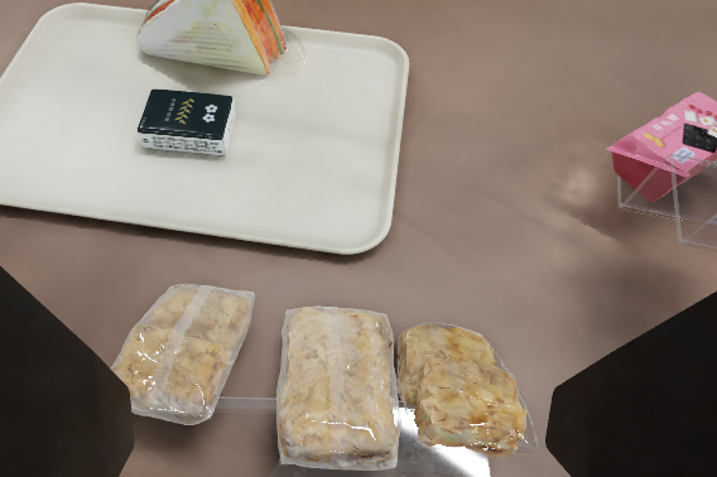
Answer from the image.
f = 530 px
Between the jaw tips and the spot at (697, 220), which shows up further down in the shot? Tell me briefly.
The jaw tips are further down in the shot.
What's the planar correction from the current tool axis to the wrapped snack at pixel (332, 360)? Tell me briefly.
Shift 1.8 cm right and 8.2 cm down.
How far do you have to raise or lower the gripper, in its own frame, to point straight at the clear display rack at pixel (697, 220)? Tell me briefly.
0.3 cm up in the wrist view.
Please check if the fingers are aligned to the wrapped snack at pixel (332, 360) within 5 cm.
no
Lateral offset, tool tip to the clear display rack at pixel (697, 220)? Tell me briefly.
Best guess: 23.9 cm right.
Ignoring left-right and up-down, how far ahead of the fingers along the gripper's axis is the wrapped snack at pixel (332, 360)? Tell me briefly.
The wrapped snack at pixel (332, 360): 22.0 cm.
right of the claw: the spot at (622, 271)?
yes
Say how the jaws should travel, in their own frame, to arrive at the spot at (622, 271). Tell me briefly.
It's 25.1 cm right, 4.7 cm down and 31.6 cm forward.
